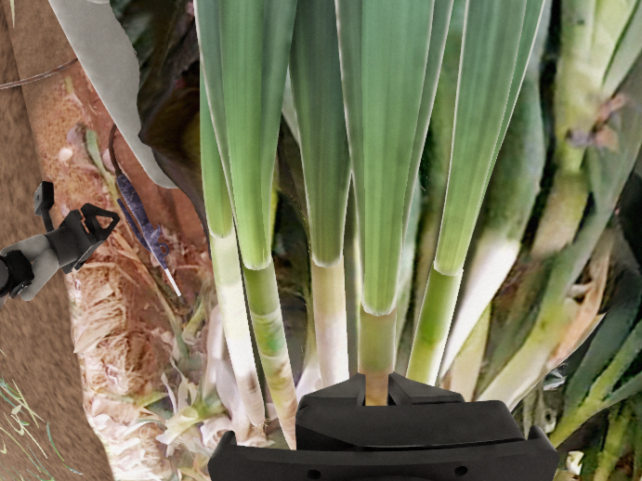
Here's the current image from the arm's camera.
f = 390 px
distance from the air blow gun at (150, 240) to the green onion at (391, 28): 68 centimetres
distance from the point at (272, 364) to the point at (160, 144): 15 centimetres
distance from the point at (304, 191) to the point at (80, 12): 53 centimetres
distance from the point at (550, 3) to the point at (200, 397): 48 centimetres
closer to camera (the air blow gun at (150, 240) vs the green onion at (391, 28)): The green onion
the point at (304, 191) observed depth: 18 centimetres
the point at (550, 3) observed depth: 12 centimetres
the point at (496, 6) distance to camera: 11 centimetres
